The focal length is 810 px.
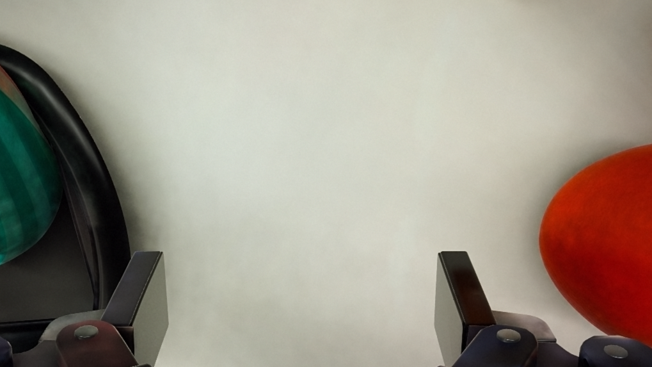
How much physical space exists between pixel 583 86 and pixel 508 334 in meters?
0.188

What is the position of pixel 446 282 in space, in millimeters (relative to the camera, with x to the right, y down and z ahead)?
(28, 23, 185)

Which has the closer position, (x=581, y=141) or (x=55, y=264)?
(x=581, y=141)

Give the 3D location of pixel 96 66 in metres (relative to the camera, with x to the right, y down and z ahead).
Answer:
(-0.096, -0.049, 0.336)

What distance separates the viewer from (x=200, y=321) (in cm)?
37.7

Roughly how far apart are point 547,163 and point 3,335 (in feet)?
0.850

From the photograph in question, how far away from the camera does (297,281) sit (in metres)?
0.363

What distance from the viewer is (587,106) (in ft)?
1.051

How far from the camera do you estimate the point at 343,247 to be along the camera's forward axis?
1.163 feet

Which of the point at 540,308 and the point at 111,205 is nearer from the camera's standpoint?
the point at 111,205

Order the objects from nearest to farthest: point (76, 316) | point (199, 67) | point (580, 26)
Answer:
point (76, 316), point (580, 26), point (199, 67)

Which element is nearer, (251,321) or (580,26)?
(580,26)

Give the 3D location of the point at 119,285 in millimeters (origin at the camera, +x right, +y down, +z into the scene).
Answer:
(-46, 23, 180)

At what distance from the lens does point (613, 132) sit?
12.72 inches

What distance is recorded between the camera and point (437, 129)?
330 mm

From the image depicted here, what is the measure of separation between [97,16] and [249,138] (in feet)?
0.260

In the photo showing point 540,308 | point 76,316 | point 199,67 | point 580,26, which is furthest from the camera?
point 540,308

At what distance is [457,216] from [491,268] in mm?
29

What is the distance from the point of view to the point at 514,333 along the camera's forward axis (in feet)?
0.510

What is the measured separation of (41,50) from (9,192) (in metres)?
0.068

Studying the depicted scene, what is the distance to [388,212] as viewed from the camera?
1.136 ft

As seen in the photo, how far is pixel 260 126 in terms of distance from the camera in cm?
33.8

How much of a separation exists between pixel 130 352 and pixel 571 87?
0.226 m
